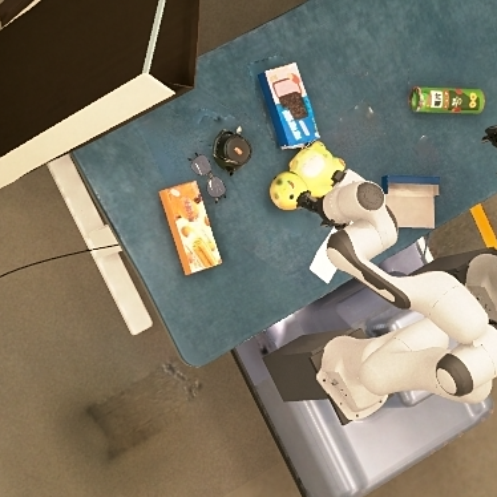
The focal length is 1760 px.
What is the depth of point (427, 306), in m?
4.037
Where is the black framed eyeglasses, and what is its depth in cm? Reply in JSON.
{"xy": [199, 161], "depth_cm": 454.3}
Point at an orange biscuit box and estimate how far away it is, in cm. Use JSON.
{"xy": [196, 221], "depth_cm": 448.4}
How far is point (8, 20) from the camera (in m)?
4.834
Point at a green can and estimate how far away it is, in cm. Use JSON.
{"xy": [451, 104], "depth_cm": 481.1}
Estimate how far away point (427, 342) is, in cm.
433.4
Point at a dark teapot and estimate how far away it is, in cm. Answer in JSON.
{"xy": [225, 164], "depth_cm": 455.3}
